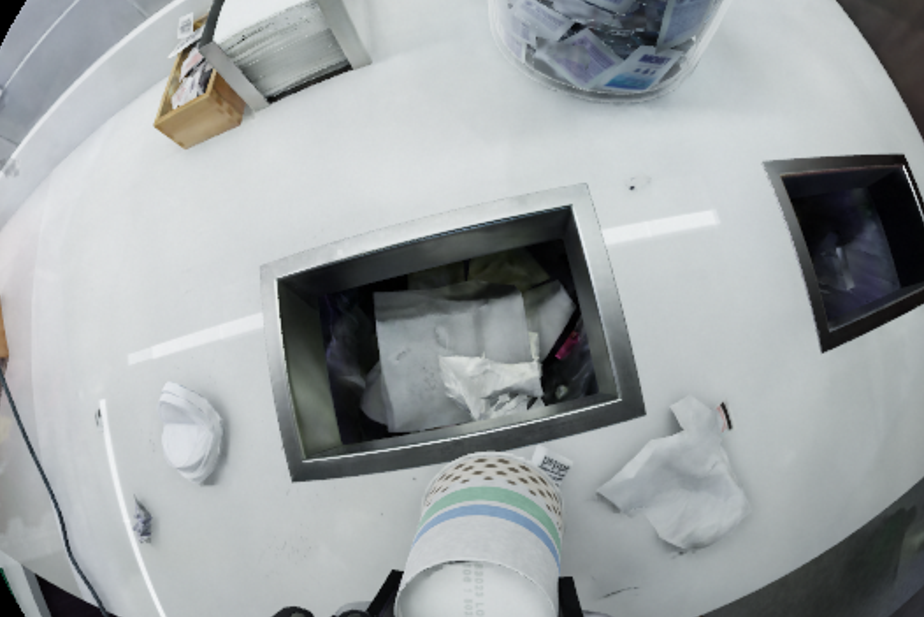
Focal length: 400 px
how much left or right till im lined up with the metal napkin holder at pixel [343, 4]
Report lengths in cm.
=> 13.1 cm to the left
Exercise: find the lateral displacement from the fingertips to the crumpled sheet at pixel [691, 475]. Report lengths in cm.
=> 14.7 cm to the right
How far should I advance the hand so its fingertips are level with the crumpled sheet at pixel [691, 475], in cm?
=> 12.0 cm
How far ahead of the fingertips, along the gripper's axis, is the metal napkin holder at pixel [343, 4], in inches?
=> 1.9 in
